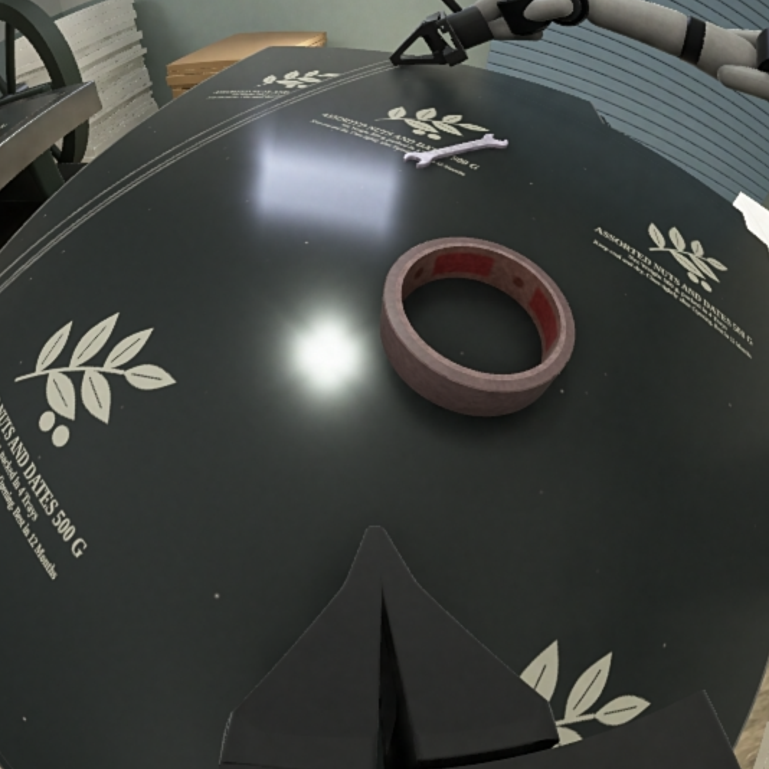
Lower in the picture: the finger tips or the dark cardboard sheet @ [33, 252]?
the finger tips
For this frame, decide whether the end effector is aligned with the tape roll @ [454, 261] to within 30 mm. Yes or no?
no
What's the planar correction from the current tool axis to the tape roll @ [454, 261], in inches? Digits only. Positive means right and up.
(1.8, 2.6)
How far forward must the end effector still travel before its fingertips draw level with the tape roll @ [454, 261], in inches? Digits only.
5.2
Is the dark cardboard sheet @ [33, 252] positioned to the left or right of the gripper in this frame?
left
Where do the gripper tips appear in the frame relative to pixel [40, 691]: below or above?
above
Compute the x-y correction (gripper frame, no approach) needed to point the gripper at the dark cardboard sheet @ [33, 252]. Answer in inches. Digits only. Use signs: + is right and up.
(-10.4, 3.5)
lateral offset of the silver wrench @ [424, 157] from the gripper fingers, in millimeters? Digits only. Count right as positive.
46
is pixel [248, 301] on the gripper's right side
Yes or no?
no
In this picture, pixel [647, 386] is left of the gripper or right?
right
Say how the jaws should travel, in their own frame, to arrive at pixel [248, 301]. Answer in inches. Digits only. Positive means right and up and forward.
(-2.5, 1.8, 4.8)
